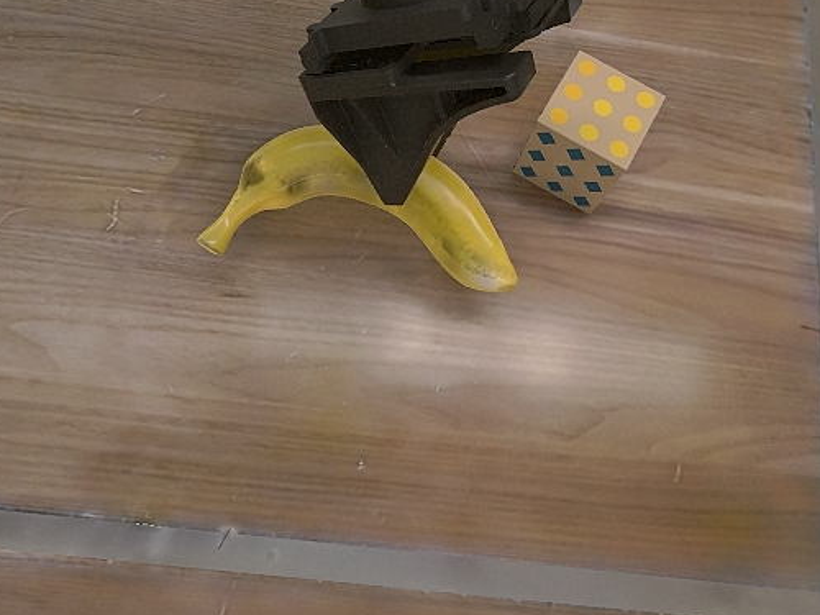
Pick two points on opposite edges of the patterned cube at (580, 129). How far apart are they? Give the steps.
Physical size ≈ 5.5 cm
Edges: (543, 109), (632, 158)
Size in pixels = √((632 − 543)² + (158 − 109)²) = 102 px
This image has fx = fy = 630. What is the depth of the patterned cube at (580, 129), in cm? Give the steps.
Depth = focal length × physical size / size in pixels = 630 × 5.5 / 102 = 34.0 cm
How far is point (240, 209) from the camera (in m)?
0.336
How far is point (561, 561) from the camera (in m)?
0.336
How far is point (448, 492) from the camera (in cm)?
34.1
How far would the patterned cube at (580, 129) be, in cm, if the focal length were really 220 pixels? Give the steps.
Depth = focal length × physical size / size in pixels = 220 × 5.5 / 102 = 11.9 cm
